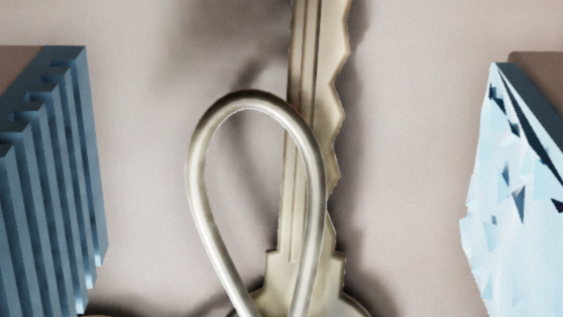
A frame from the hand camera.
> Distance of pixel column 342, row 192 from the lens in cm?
~9.5cm
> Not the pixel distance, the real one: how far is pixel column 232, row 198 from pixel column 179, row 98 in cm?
~1.5cm
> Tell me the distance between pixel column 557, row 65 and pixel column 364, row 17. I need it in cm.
~2.8cm
